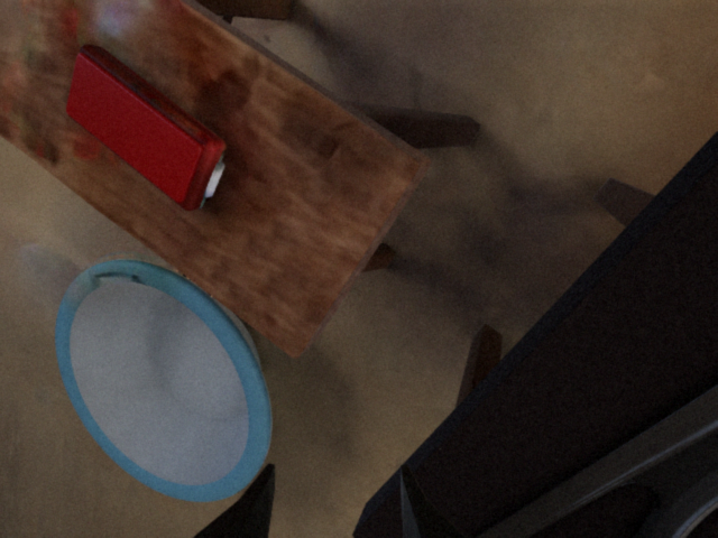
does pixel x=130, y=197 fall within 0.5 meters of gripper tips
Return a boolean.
true
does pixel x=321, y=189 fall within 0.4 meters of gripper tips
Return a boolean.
true
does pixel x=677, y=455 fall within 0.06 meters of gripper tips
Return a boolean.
false
